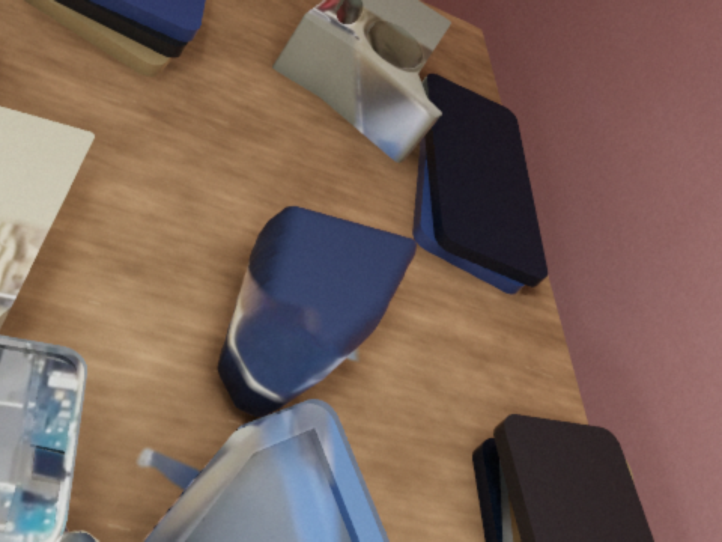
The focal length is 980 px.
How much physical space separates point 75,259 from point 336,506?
151 millimetres

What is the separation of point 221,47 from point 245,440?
28.0cm

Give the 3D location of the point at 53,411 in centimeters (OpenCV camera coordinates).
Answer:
(-8.7, 4.0, 28.1)

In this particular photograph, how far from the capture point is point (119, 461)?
1.142 ft

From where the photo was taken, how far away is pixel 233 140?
0.487 meters

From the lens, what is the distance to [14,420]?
0.274m

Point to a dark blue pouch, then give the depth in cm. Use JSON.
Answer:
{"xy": [306, 273], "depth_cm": 39.0}

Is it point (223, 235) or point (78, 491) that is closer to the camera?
point (78, 491)

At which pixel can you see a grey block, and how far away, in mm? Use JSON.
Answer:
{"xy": [361, 38], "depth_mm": 535}

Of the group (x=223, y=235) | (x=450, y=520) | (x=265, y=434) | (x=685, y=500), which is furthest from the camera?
(x=685, y=500)

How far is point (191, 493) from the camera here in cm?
29.2

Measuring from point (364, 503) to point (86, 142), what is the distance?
18.6 centimetres

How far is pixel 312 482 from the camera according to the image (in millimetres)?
321

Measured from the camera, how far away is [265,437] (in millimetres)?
318

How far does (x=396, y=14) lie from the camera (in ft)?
1.877

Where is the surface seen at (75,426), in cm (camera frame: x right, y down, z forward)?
(-8.0, 4.4, 27.9)

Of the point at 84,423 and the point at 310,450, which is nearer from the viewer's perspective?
the point at 310,450

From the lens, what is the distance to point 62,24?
0.472 m

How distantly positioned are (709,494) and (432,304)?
0.166 meters
